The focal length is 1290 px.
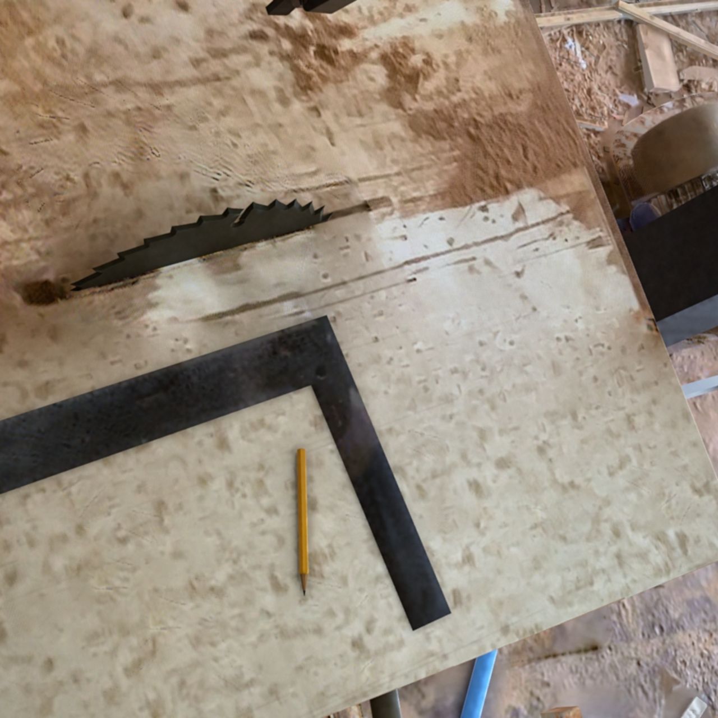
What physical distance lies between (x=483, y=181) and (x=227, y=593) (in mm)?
456

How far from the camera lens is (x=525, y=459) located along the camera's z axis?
1.131 meters

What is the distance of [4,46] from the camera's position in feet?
3.435

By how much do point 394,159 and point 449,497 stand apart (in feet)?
1.017

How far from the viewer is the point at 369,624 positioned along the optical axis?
40.58 inches

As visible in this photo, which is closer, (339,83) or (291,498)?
(291,498)

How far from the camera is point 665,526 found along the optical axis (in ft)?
3.836

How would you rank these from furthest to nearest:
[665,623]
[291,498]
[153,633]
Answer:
1. [665,623]
2. [291,498]
3. [153,633]

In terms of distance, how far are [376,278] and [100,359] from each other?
256mm

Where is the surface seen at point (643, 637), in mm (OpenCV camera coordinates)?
(441, 431, 1998)

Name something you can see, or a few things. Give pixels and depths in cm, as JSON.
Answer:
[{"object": "circular saw blade", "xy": [146, 259], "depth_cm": 101.8}, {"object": "yellow pencil", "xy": [304, 574], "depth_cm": 101.4}]

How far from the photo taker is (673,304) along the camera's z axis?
167.5 centimetres

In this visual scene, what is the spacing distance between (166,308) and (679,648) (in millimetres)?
1283

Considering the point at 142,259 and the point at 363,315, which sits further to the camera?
the point at 363,315

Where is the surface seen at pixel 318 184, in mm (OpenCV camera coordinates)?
(-35, -153, 1127)

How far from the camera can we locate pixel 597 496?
1.149 meters

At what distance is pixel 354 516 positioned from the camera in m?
1.052

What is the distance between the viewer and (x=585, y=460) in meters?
1.155
